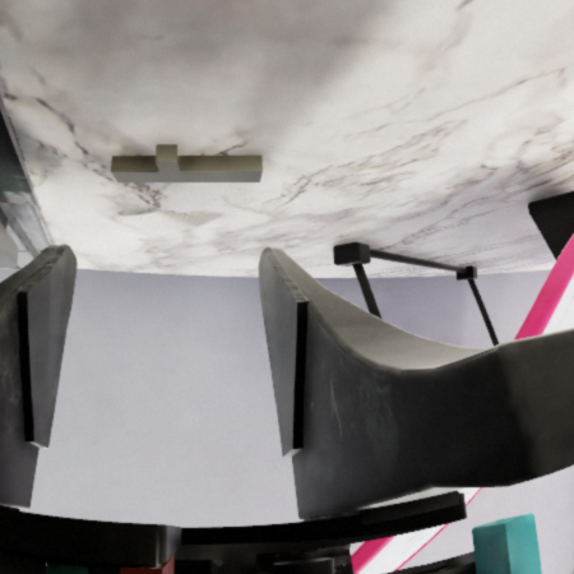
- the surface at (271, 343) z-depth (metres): 0.140
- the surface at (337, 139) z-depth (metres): 0.129
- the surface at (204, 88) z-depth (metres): 0.096
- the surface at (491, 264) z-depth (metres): 0.466
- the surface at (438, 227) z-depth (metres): 0.260
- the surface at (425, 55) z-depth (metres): 0.087
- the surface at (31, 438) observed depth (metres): 0.106
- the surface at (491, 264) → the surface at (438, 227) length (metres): 0.240
